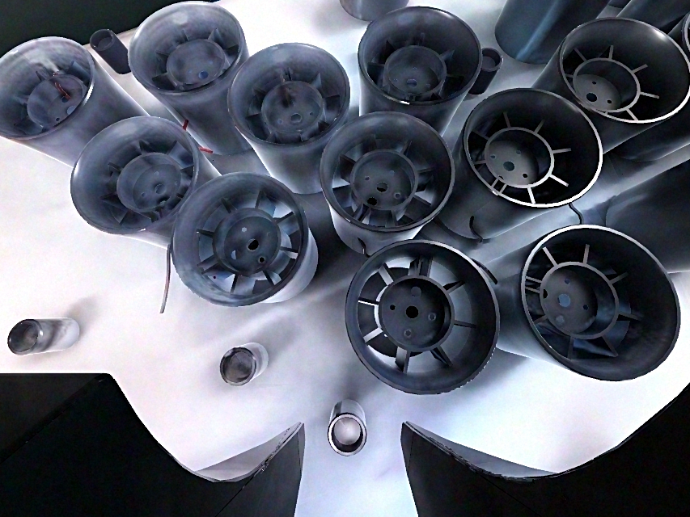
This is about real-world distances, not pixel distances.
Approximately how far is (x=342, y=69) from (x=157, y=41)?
0.101m

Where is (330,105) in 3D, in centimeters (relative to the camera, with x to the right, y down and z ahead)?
(-0.7, -7.7, 13.2)

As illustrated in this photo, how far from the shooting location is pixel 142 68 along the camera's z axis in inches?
5.09

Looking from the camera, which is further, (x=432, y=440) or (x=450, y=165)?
(x=450, y=165)

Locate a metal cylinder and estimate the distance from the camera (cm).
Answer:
(343, 439), 12.2 cm

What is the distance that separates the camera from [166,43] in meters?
0.140

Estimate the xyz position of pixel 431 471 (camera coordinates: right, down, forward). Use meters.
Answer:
(0.026, 0.065, 0.080)

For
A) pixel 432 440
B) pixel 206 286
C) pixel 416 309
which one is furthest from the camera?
pixel 416 309

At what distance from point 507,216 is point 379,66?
9.5cm

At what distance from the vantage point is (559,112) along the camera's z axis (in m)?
0.117

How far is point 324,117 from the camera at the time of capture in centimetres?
13.3

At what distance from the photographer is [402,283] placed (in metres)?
0.115

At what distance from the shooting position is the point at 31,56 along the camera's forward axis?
0.435ft

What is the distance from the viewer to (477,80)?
0.163 m

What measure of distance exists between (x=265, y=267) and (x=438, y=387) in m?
0.081

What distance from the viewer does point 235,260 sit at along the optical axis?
0.121 meters

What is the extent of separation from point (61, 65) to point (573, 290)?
0.276m

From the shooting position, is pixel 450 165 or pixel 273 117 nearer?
pixel 450 165
